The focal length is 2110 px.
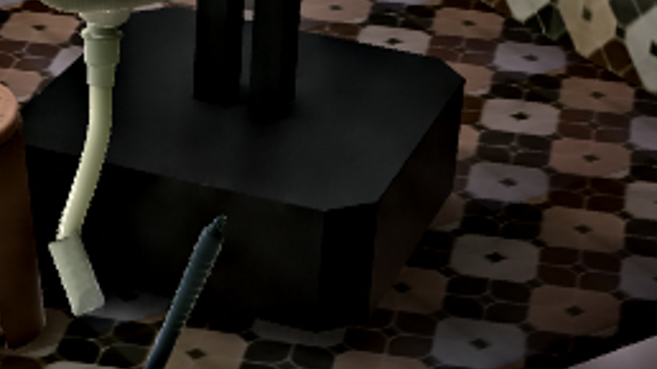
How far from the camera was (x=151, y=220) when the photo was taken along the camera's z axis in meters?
3.174

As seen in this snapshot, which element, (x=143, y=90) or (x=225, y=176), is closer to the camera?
(x=225, y=176)

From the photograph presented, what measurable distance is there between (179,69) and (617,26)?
1.061m

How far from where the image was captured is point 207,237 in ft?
8.795

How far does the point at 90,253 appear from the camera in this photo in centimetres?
323.7

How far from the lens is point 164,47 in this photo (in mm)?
3543

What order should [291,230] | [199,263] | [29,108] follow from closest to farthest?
1. [199,263]
2. [291,230]
3. [29,108]

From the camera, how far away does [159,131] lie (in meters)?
3.262

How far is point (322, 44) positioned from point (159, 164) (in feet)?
1.768

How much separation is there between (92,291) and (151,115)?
0.761 meters

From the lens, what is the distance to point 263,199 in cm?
309.3

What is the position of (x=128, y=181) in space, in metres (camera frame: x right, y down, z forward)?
(-0.300, -0.004, 3.158)

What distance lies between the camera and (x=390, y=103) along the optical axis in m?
3.408

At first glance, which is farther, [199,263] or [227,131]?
[227,131]

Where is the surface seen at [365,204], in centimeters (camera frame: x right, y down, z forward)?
(5.4, 3.0, 309.6)

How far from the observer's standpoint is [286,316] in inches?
124.74

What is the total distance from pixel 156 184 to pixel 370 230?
1.071ft
